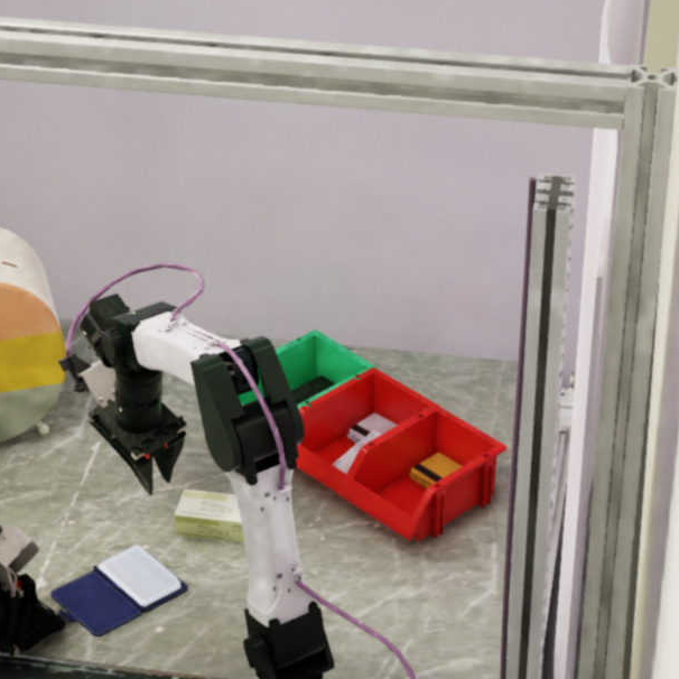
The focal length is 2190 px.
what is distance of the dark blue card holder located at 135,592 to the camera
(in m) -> 2.73
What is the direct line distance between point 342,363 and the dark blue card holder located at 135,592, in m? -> 0.50
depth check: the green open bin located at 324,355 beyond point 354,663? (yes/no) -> Yes.
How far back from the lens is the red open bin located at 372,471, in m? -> 2.88
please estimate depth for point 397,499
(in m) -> 2.90
